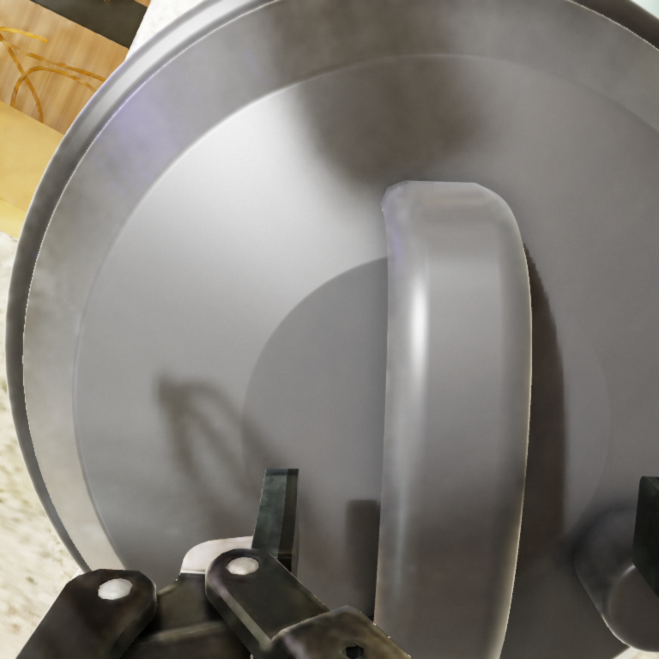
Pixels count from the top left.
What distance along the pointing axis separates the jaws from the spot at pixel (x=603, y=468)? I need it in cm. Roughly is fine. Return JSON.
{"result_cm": 3}
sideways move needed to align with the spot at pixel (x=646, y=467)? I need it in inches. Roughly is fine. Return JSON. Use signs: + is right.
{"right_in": 2}
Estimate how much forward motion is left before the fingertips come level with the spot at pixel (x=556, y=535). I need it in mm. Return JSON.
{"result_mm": 27}
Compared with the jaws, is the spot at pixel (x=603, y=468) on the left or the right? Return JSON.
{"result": "right"}
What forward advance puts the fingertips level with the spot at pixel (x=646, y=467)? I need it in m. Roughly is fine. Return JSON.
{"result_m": 0.03}
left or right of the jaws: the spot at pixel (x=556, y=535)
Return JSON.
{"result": "right"}
